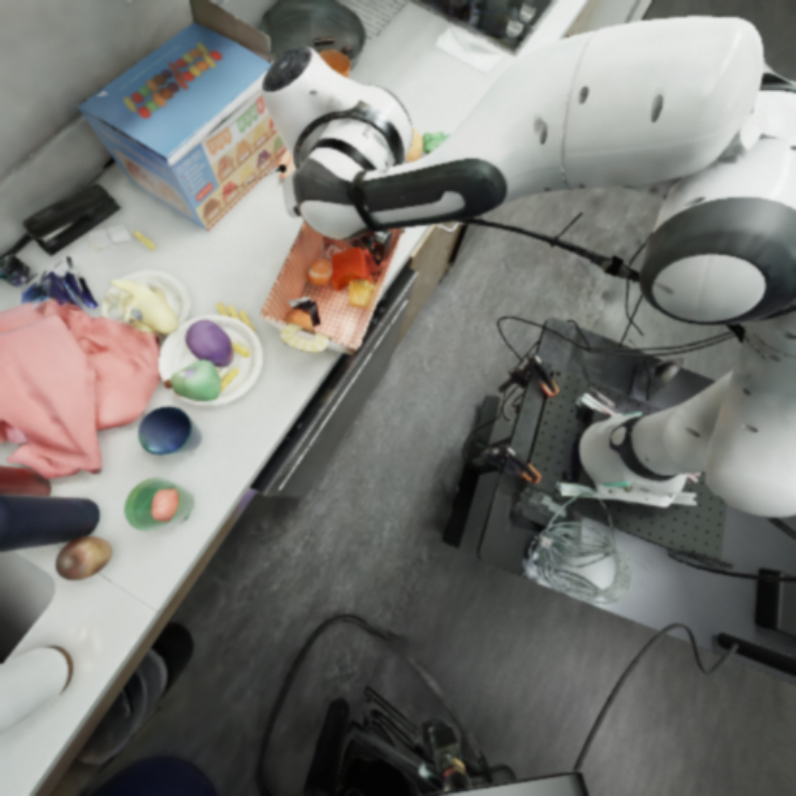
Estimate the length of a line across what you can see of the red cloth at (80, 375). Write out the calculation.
True size ≈ 27.9 cm
Endpoints: (80, 308), (80, 469)
Size in the image = 469 − 308 = 161 px
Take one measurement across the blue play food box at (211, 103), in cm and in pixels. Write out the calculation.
True size ≈ 37.6 cm
Endpoints: (129, 181), (270, 49)
Size in the image = √((270 − 129)² + (181 − 49)²) = 193 px
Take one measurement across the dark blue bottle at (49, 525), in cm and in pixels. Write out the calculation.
True size ≈ 7.1 cm
Endpoints: (49, 496), (49, 545)
Size in the image = 545 − 496 = 49 px
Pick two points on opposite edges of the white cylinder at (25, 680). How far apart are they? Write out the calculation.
True size ≈ 7.8 cm
Endpoints: (11, 659), (43, 707)
Size in the image = √((43 − 11)² + (707 − 659)²) = 58 px
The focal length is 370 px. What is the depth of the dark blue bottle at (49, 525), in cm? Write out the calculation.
Depth = focal length × true size / size in the image = 370 × 7.1 / 49 = 53.6 cm
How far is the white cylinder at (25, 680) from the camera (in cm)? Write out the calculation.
Depth = focal length × true size / size in the image = 370 × 7.8 / 58 = 49.8 cm
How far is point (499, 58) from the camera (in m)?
0.998
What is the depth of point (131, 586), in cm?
59.5
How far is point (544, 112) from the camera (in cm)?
29.6
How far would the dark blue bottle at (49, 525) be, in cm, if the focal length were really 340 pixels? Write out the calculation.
Depth = focal length × true size / size in the image = 340 × 7.1 / 49 = 49.3 cm
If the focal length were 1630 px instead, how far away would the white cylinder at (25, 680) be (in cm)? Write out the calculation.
Depth = focal length × true size / size in the image = 1630 × 7.8 / 58 = 219.2 cm
